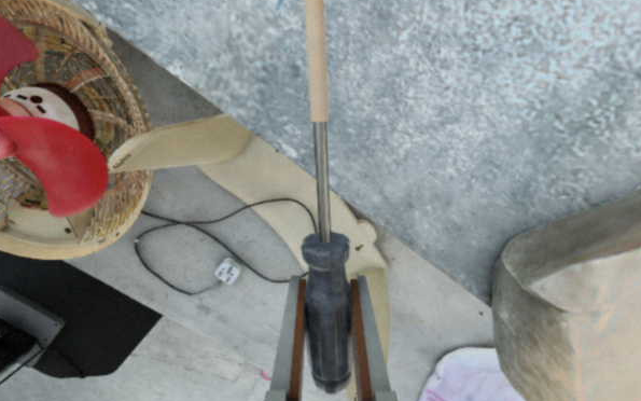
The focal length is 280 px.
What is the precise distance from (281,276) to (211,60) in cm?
52.9

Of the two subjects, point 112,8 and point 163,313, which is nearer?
point 112,8

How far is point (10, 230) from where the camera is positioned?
461 mm

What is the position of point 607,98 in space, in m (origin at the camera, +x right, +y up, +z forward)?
(0.147, 0.052, 0.141)

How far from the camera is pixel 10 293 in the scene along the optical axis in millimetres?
683

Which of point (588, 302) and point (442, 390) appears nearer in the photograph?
point (588, 302)

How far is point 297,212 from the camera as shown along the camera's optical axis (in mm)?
541

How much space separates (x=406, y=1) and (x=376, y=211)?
4.06 inches

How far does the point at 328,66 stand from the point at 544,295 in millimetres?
144

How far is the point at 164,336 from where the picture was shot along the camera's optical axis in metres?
1.009

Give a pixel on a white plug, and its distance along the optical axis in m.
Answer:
[228,268], 0.565 m

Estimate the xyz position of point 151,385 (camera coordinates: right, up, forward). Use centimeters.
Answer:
(-72.7, -79.3, 120.6)

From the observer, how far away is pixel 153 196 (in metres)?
0.550

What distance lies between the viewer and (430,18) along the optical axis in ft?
0.424

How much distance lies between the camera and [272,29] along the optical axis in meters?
0.129

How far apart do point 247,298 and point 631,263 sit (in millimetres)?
621

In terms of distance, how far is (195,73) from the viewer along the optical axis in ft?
0.442

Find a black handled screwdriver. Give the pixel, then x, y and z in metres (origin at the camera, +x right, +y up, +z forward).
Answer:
(330, 376), at (0.004, -0.075, 0.120)

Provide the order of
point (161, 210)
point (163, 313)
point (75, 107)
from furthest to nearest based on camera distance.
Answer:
point (163, 313)
point (161, 210)
point (75, 107)
